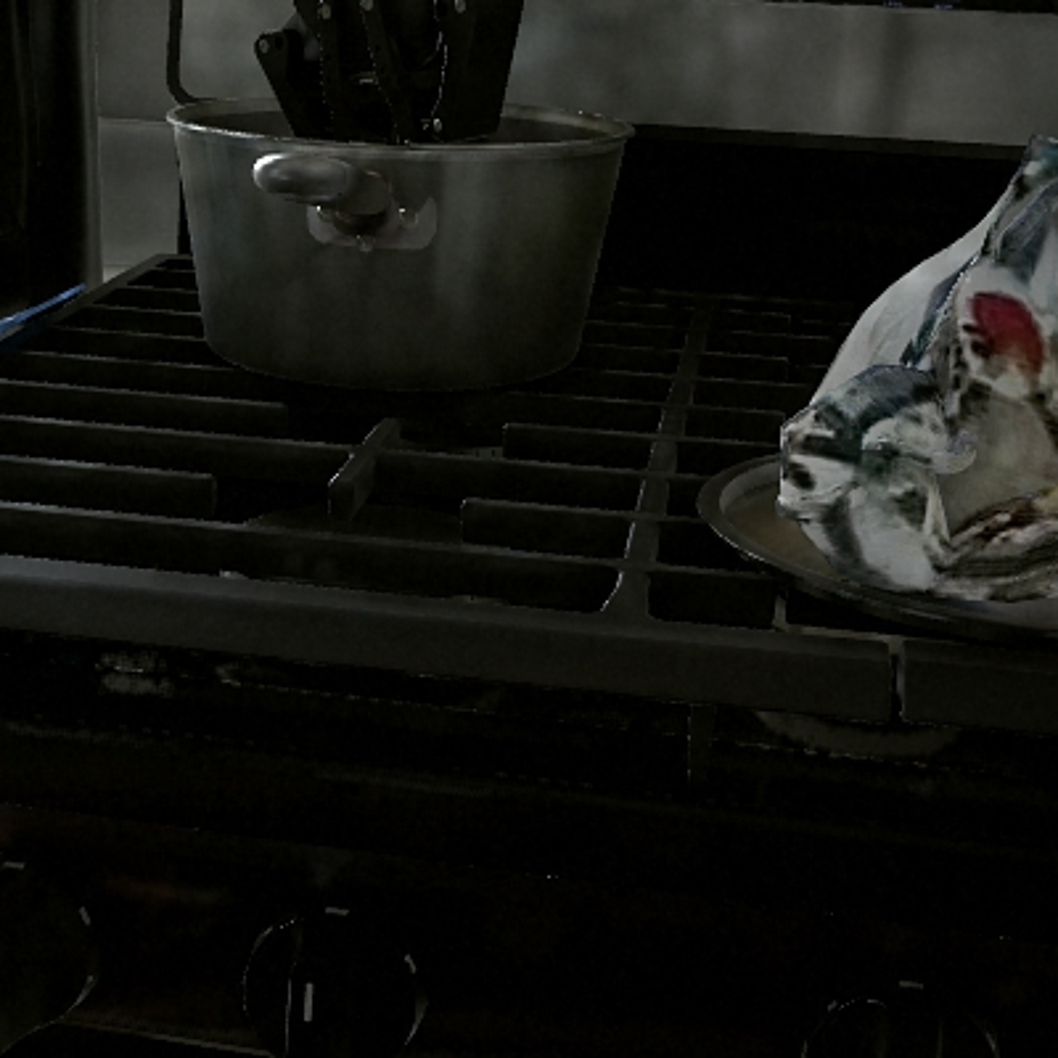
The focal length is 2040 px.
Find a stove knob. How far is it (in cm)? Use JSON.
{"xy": [363, 950], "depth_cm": 56.3}
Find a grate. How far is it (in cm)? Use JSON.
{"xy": [75, 379], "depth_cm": 84.5}
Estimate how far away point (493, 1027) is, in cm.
58.6
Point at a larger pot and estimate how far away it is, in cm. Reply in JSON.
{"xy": [326, 300], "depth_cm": 78.9}
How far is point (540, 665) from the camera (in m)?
0.55
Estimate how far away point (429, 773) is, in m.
0.56
